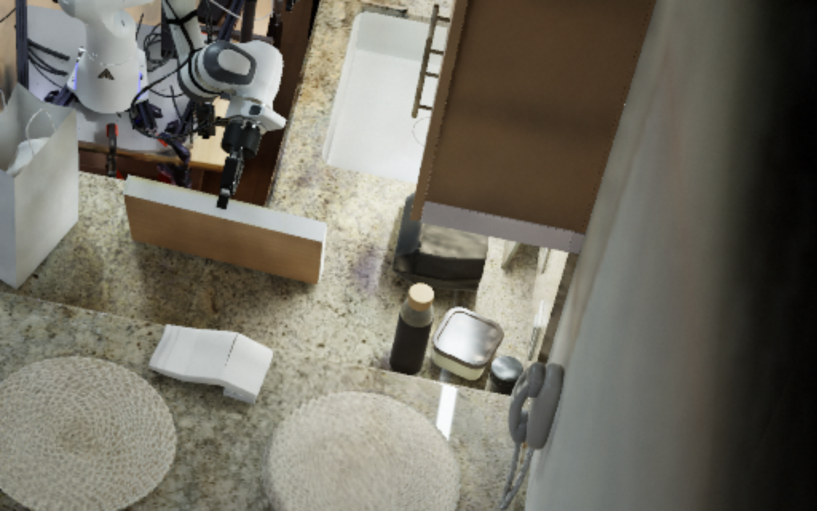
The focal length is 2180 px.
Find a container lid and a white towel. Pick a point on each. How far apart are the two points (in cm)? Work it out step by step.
Container lid: at (457, 334), depth ≈ 453.9 cm
White towel: at (216, 353), depth ≈ 429.3 cm
Gap in the image plane ≈ 48.2 cm
Depth gap = 453.9 − 429.3 = 24.6 cm
Total distance = √(gap in the image plane² + depth gap²) = √(48.2² + 24.6²) = 54.1 cm
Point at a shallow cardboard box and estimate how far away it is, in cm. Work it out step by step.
Position in the image: (240, 245)
Edge pixels: (124, 205), (323, 254)
Span in pixels = √((323 − 124)² + (254 − 205)²) = 205 px
Actual span ≈ 41.6 cm
Distance = focal length × actual span / span in pixels = 2180 × 41.6 / 205 = 442.4 cm
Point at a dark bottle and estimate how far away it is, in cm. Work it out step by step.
Position in the image: (409, 340)
Edge pixels: (394, 334), (427, 342)
Span in pixels = √((427 − 394)² + (342 − 334)²) = 34 px
Actual span ≈ 7.0 cm
Distance = focal length × actual span / span in pixels = 2180 × 7.0 / 34 = 448.8 cm
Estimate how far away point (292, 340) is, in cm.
455.0
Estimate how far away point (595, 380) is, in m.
3.291
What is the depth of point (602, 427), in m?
3.081
